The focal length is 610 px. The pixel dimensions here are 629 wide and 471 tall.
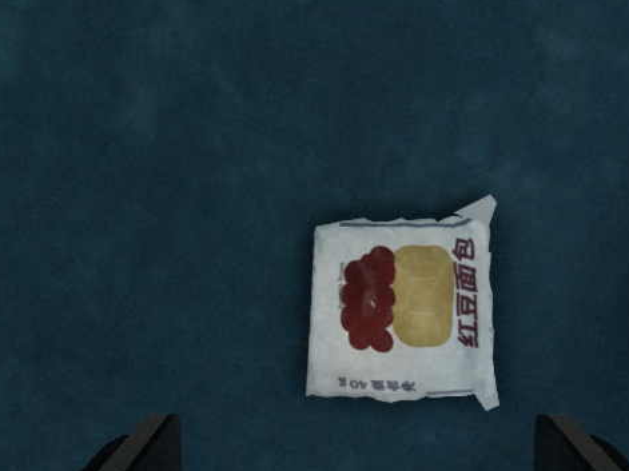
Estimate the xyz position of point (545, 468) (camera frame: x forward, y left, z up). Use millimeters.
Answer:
(135, -53, -53)

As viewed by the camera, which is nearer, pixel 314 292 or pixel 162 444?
pixel 162 444

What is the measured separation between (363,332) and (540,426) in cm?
15.7

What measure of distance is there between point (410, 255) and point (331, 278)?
40mm

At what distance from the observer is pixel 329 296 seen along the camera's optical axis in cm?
30.1

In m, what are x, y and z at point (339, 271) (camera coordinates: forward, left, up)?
(0.298, -0.013, -0.018)

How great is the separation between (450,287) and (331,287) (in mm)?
58

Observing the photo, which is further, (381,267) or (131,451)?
(381,267)

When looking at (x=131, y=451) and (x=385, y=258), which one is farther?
(x=385, y=258)

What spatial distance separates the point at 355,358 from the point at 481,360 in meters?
0.07

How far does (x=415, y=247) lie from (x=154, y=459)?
18.6 cm

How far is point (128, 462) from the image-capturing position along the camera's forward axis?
0.12 meters

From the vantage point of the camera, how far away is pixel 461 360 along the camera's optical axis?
0.30 metres

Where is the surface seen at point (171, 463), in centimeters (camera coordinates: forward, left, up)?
(14.1, 3.2, -5.2)

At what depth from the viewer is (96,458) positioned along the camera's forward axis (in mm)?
131

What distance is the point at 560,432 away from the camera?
0.421 feet

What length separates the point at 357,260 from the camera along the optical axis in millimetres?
297

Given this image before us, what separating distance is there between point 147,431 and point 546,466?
0.09 metres

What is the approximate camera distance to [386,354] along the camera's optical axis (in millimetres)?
295

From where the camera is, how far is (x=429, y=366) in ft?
0.97

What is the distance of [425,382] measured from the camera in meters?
0.30
